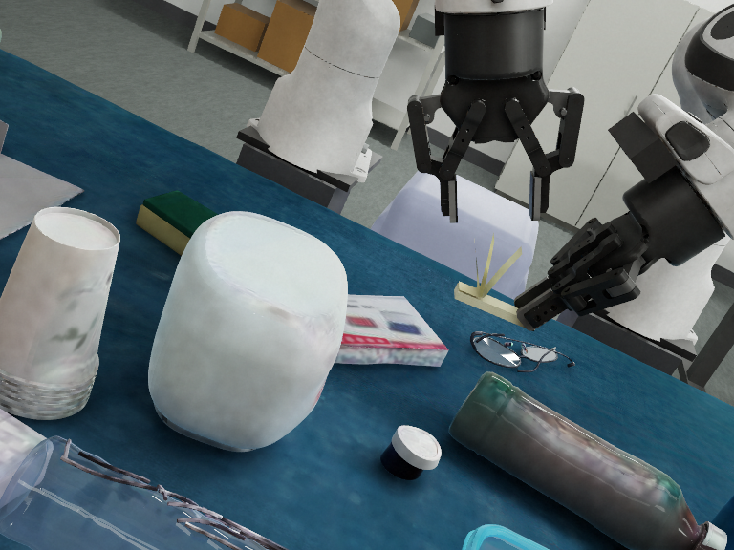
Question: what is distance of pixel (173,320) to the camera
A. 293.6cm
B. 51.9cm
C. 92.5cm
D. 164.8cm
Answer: B

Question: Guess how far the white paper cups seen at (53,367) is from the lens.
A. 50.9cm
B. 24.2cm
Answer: A

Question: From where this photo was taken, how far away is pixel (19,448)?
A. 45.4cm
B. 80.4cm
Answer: A

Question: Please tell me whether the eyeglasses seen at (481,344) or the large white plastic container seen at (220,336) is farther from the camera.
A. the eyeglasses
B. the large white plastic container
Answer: A

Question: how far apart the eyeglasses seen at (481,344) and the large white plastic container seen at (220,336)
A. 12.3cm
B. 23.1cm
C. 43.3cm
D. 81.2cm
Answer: C

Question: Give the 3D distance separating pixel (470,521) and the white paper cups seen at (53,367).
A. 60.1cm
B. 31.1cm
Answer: B

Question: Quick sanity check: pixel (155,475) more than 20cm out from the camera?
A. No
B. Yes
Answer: B

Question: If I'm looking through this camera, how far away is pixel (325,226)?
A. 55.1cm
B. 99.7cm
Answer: B

